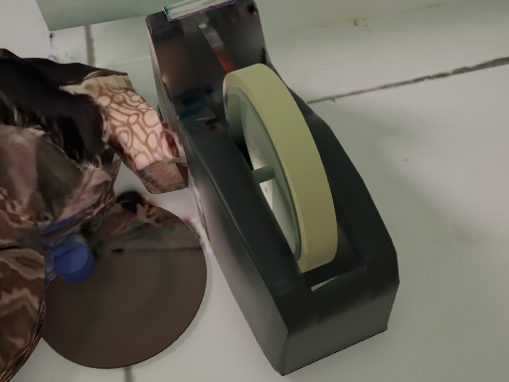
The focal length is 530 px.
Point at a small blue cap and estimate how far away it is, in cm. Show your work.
Position in the image: (70, 269)
Edge pixels: (61, 245), (86, 278)
Size in pixels = sqrt((86 - 61)^2 + (278 - 245)^2) = 41 px
Physical size ≈ 1.9 cm
Depth = focal length * physical size / size in pixels = 530 * 1.9 / 41 = 24.6 cm
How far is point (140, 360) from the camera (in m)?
0.232
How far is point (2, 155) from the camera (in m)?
0.264
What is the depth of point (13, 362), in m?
0.223
